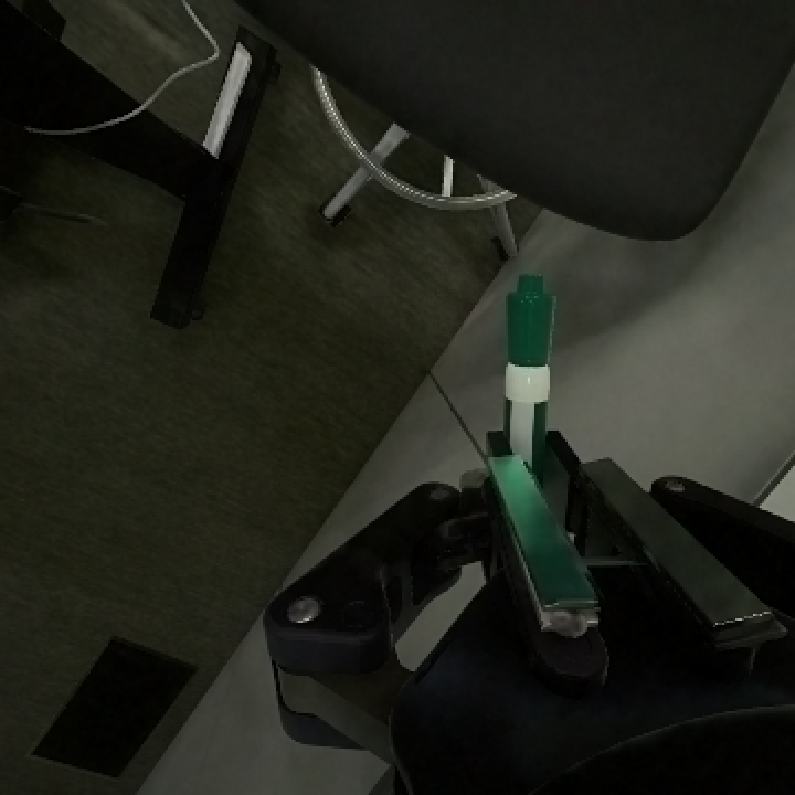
**Ignoring left-right and up-down, how far ahead of the fingers along the approach axis is the black chair located at x=458, y=80? Use a full sentence.**
Projected onto the approach axis, the distance from the fingertips to the black chair located at x=458, y=80 comes to 21.2cm.

**To get the black chair located at x=458, y=80 straight ahead of the gripper, up or down in its camera view? Use a full sentence.**
Seen from the hand camera, aiming at the black chair located at x=458, y=80 calls for a shift up.

**distance left right from fingers to the black chair located at x=458, y=80? Use a full sentence.**
Taken left-right from the claw, the black chair located at x=458, y=80 is located 1.5cm to the left.

